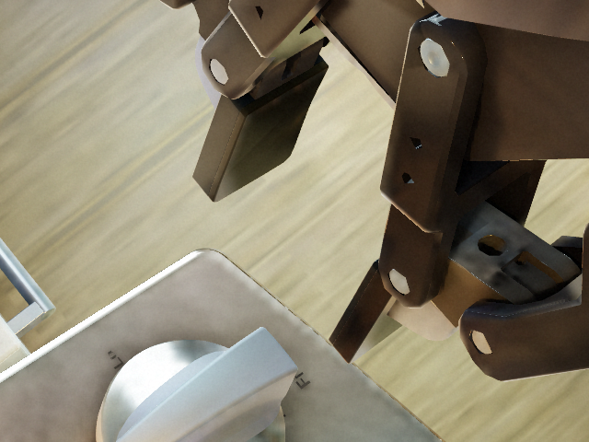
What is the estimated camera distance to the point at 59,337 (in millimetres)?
423

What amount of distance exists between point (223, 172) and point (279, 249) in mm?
1079

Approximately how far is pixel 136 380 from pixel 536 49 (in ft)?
0.72

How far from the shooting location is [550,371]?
239 mm

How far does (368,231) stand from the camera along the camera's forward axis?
54.29 inches

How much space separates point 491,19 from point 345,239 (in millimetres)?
1195

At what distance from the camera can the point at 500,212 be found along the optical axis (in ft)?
0.87

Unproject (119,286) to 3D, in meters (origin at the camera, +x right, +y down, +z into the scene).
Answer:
(-0.161, 0.060, 1.370)

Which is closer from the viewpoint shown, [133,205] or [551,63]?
[551,63]

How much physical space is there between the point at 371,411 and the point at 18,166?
1015mm

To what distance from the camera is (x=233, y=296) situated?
1.453 ft

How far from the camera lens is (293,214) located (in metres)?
1.39

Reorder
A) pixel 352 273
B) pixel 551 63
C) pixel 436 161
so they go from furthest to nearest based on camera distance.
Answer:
1. pixel 352 273
2. pixel 436 161
3. pixel 551 63

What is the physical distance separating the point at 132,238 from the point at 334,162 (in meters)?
0.20

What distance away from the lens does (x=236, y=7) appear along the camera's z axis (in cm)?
24.9

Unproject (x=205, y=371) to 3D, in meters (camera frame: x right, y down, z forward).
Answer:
(-0.023, 0.039, 0.386)

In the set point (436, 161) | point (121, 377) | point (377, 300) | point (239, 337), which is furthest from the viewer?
point (239, 337)

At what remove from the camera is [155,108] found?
55.86 inches

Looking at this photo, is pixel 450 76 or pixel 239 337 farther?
pixel 239 337

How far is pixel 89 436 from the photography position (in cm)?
41.1

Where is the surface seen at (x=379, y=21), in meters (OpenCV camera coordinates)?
(0.013, -0.031, 0.232)

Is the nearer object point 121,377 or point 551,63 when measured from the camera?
point 551,63
